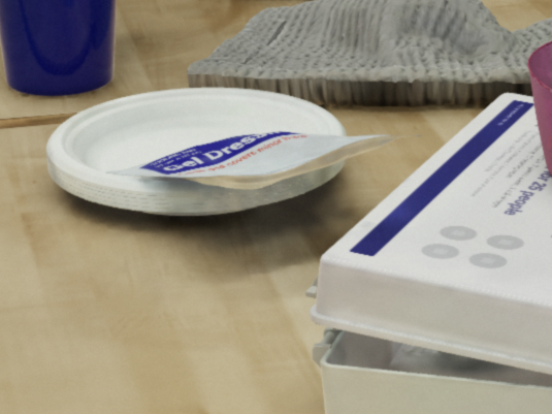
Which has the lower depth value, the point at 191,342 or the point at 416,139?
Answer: point at 191,342
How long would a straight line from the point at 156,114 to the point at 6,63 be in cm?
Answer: 14
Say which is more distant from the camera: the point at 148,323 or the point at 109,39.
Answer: point at 109,39
